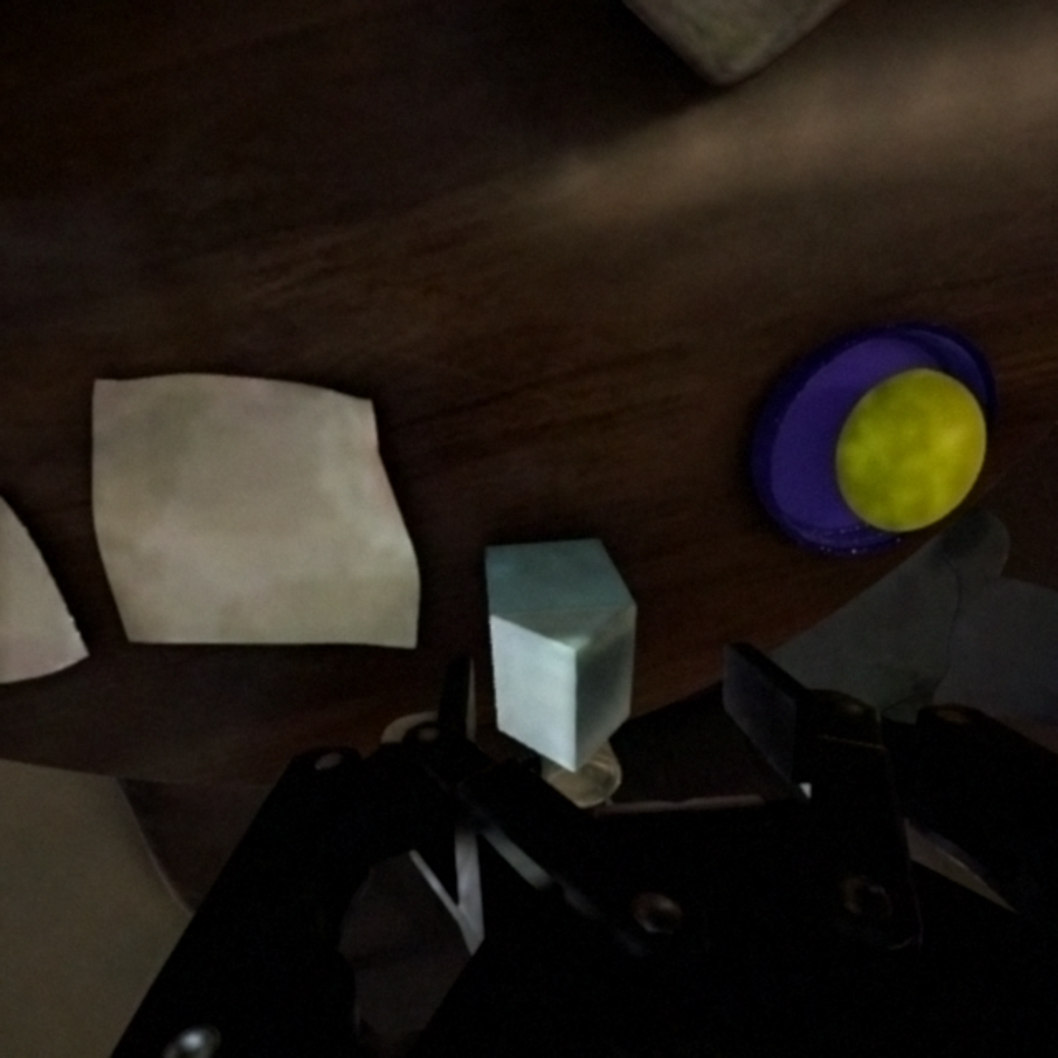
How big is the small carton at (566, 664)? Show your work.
Actual size ~ 8.7 cm
Opposite edges: (557, 542), (575, 771)
Apparent size = sqrt((575 - 557)**2 + (771 - 542)**2) = 230 px
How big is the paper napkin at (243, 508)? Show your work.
Actual size ~ 11.7 cm
Opposite edges: (92, 506), (399, 512)
Apparent size = sqrt((399 - 92)**2 + (512 - 506)**2) = 307 px
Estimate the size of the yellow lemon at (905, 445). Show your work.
Actual size ~ 4.9 cm
Opposite edges: (860, 400), (961, 500)
Apparent size = sqrt((961 - 860)**2 + (500 - 400)**2) = 142 px
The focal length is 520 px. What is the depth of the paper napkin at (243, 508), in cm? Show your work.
Depth = focal length * actual size / apparent size = 520 * 11.7 / 307 = 19.8 cm
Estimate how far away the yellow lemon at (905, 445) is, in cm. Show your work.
Depth = focal length * actual size / apparent size = 520 * 4.9 / 142 = 17.9 cm
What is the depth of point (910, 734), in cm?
11.0
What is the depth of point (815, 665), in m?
1.113
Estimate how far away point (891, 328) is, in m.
0.187
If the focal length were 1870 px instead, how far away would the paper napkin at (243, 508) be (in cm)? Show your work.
Depth = focal length * actual size / apparent size = 1870 * 11.7 / 307 = 71.3 cm
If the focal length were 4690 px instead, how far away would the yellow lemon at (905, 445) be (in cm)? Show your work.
Depth = focal length * actual size / apparent size = 4690 * 4.9 / 142 = 161.8 cm
